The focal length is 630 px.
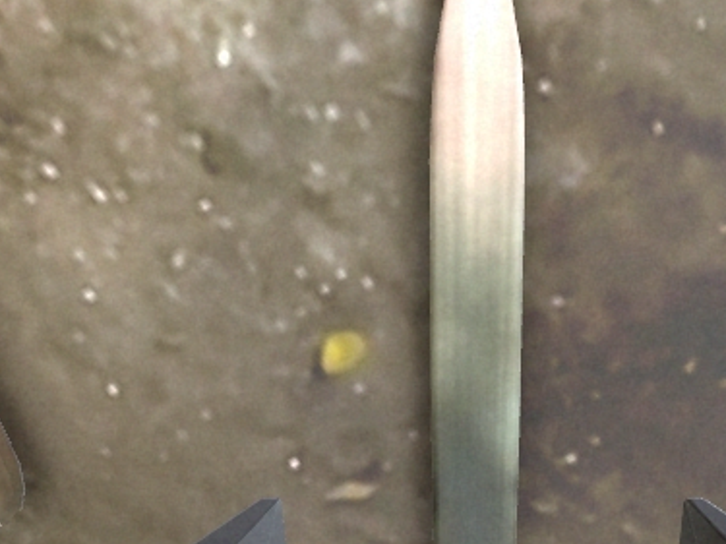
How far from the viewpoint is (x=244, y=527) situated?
0.093 meters

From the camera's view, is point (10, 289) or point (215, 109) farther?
point (10, 289)

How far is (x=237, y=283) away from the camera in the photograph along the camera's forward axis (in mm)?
164

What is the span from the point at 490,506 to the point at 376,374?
1.85 inches

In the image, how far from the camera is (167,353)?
174mm

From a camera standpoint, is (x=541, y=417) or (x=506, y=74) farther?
(x=541, y=417)

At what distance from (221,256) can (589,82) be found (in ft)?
0.316

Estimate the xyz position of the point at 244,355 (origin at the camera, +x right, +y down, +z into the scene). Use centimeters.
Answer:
(-2.8, 2.0, 17.0)

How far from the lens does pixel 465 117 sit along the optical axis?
0.135 meters

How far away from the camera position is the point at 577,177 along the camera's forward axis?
0.141 metres

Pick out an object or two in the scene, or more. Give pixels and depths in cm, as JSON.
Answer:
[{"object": "pointed flat strip", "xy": [471, 24], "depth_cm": 12.9}]

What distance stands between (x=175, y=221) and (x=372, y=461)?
8.0cm

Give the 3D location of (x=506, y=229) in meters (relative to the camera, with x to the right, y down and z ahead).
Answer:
(0.034, -0.010, 0.142)

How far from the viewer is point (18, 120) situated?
0.519ft

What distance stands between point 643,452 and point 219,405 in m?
0.113

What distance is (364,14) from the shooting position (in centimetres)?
13.7

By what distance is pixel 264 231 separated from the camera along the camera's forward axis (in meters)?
0.158

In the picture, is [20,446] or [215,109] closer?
[215,109]
